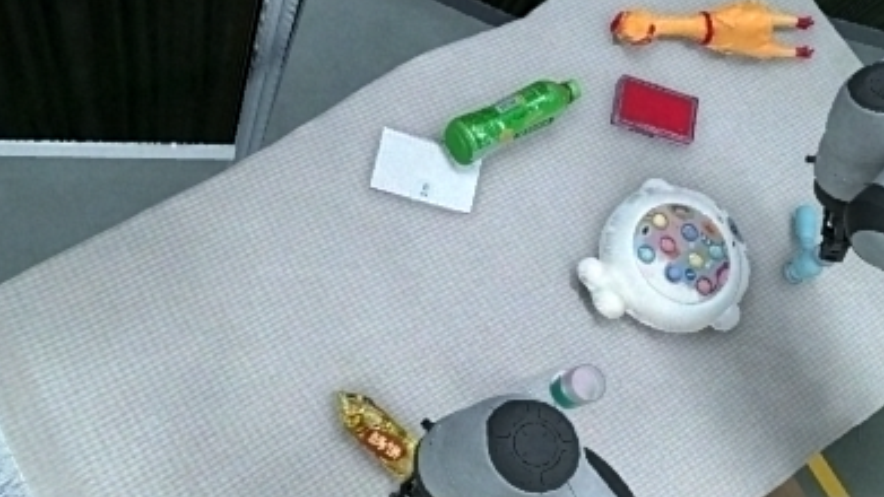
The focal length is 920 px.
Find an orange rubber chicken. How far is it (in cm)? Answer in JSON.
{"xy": [638, 25], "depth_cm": 136.9}
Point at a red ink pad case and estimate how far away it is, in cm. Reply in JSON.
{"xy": [668, 118], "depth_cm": 135.2}
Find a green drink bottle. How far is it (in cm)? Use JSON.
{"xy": [473, 132], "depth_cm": 122.4}
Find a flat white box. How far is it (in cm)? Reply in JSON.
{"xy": [414, 159], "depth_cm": 126.7}
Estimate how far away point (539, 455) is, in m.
0.67
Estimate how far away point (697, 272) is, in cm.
124.6
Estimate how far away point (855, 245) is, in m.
0.94
